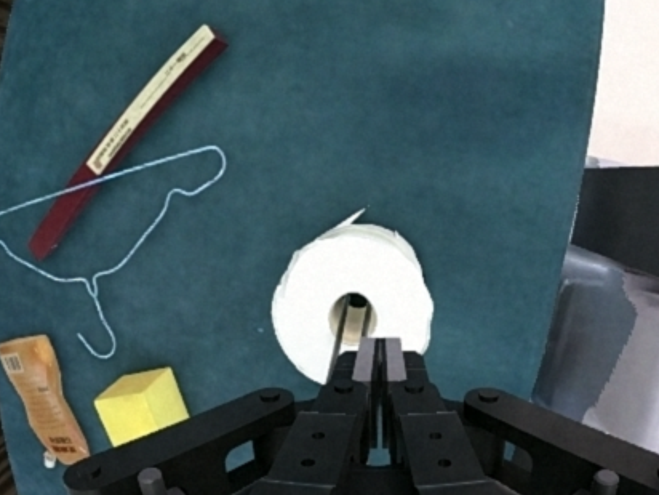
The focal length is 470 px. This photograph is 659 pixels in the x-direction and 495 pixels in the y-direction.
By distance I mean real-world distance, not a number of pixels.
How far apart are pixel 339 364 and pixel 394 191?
32.8 cm

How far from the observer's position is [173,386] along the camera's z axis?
0.499 meters

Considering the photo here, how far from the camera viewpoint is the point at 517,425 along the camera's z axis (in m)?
0.090

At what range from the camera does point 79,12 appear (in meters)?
0.464

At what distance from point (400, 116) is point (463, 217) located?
117mm

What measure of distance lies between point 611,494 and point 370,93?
0.423 metres

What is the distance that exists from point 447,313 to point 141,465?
41.2 cm

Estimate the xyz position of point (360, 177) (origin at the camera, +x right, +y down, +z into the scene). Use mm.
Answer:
(30, -69, 452)

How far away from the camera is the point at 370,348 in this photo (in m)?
0.143

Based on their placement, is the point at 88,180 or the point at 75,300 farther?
the point at 75,300

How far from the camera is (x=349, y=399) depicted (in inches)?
4.23

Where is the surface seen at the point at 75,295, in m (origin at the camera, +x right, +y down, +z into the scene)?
(-0.312, 0.054, 0.512)

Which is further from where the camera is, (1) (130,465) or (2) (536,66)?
(2) (536,66)

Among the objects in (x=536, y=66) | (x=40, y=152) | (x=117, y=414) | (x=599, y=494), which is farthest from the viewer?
(x=40, y=152)

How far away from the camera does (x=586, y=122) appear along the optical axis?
0.415 m

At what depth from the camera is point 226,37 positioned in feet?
1.473

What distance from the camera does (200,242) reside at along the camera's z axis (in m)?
0.482
